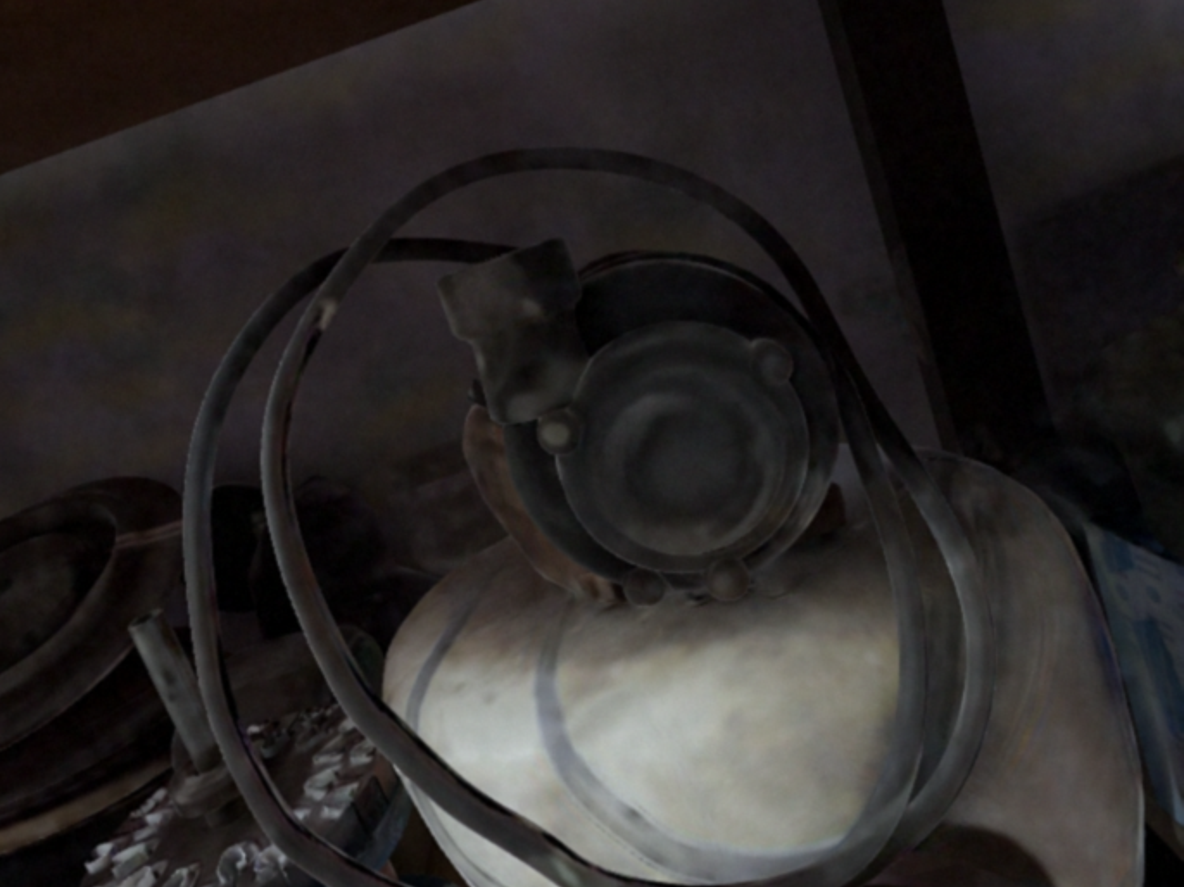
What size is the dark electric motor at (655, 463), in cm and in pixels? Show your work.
Physical span ≈ 14.4 cm
Edges: (621, 252), (677, 591)
Apparent span = √((677 − 621)² + (591 − 252)²) = 344 px
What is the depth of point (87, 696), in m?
0.58
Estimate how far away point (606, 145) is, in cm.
67.6
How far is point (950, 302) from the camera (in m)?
0.57
